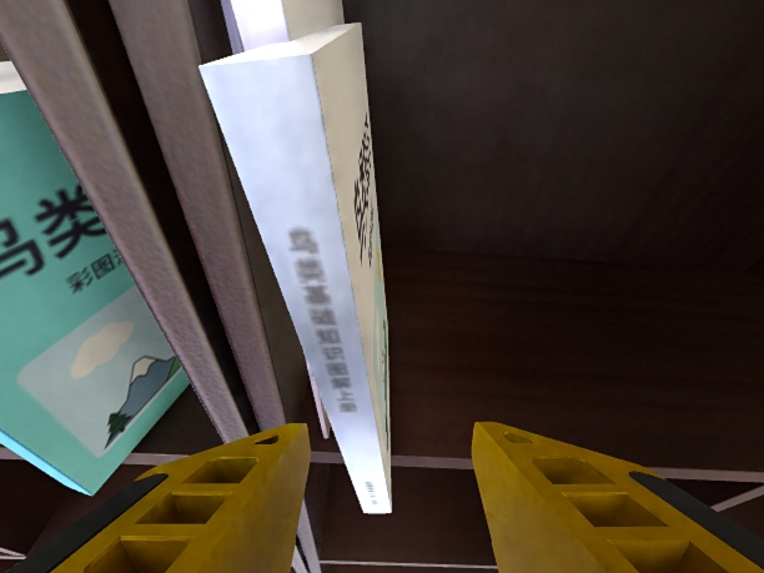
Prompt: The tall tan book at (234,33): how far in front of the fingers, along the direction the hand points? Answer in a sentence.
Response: Along where the gripper points, the separation between its tips and the tall tan book at (234,33) is 1.4 in.

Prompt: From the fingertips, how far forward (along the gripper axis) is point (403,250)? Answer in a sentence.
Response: Point (403,250) lies ahead of the gripper tips, along the gripper axis, by 14.0 in.

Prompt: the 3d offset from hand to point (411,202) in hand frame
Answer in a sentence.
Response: The hand-frame displacement from the fingertips to point (411,202) is 1.4 in right, 1.2 in up and 13.3 in forward.

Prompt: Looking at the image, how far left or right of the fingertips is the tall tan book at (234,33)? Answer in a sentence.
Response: The left/right displacement of the tall tan book at (234,33) relative to the tool tip is 1.6 in left.

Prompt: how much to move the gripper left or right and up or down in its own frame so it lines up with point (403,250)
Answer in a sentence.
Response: Aligning the claw with point (403,250) in the gripper's own frame takes 1.2 in right and 1.2 in down.

